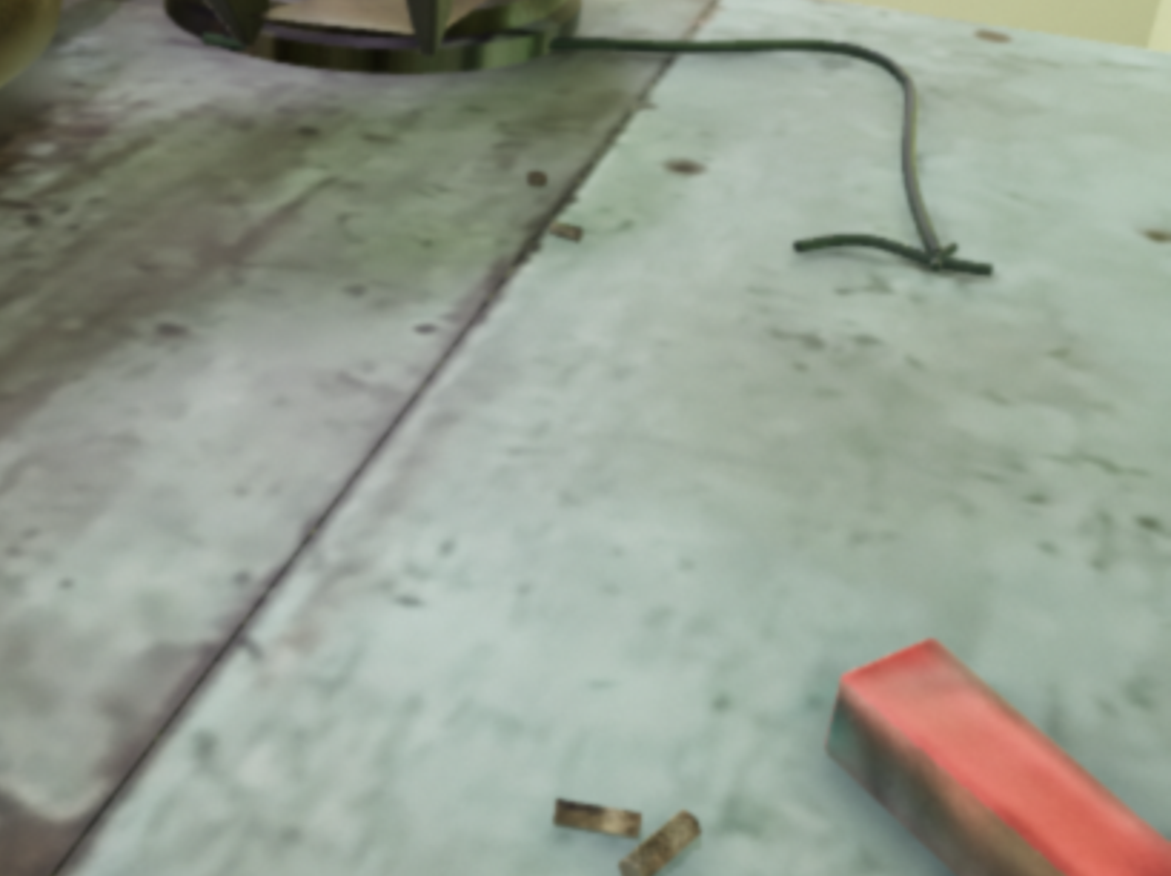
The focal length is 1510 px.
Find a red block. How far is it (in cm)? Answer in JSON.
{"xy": [974, 742], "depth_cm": 21.9}
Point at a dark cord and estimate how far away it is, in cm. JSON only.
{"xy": [911, 190], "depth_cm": 43.7}
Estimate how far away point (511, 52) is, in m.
0.528
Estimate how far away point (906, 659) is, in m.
0.235
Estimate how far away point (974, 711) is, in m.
0.225
